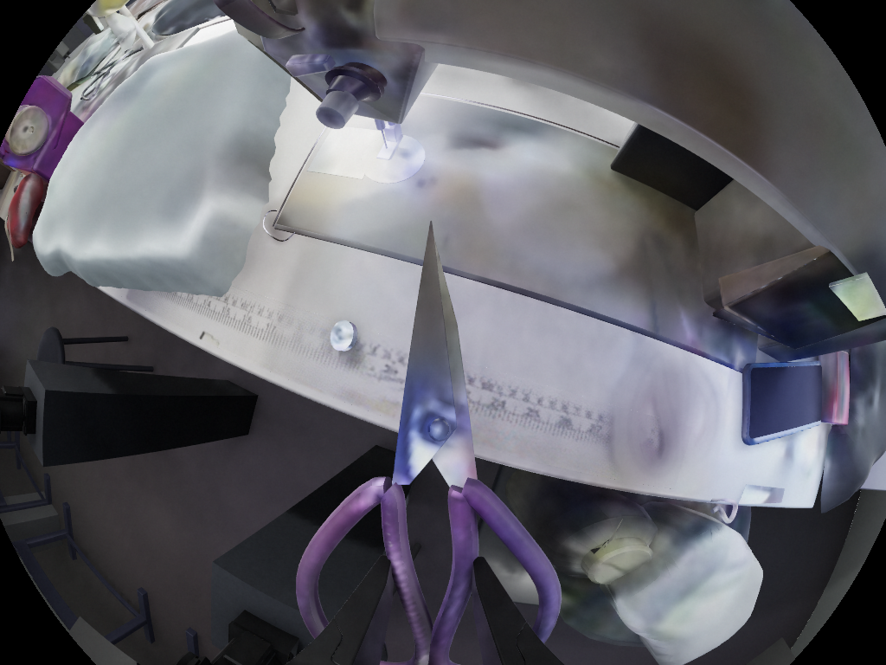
(1) How much should the claw move across and up or down to aim at the white fabric @ column 195, row 179?
Options: right 19.9 cm / down 17.9 cm | left 19.9 cm / down 17.9 cm | left 19.9 cm / up 17.9 cm | right 19.9 cm / up 17.9 cm
Solution: left 19.9 cm / up 17.9 cm
(2) To aim at the purple handled scissors @ column 430, row 380, where should the TCP go, across and up or down?
Options: right 0.2 cm / down 6.4 cm | right 0.2 cm / up 6.4 cm
Solution: right 0.2 cm / up 6.4 cm
(3) Gripper pointing at pixel column 336, row 344 with under 3 cm of offset from its axis?
Options: Yes | No
Solution: No
(4) Gripper needs to go left or right to reach the knob @ column 340, row 108?
Options: left | right
Solution: left
(5) Need to align with the smartphone @ column 765, row 394: what's my horizontal and vertical correction?
Options: left 30.5 cm / up 0.1 cm | right 30.5 cm / up 0.1 cm
Solution: right 30.5 cm / up 0.1 cm
(6) What move do the gripper fingers need, in their own frame, to reach pixel column 698, row 321?
Options: left 22.2 cm / up 5.9 cm / forward 14.1 cm | right 22.2 cm / down 5.9 cm / forward 14.1 cm | left 22.2 cm / down 5.9 cm / forward 14.1 cm | right 22.2 cm / up 5.9 cm / forward 14.1 cm
Solution: right 22.2 cm / up 5.9 cm / forward 14.1 cm
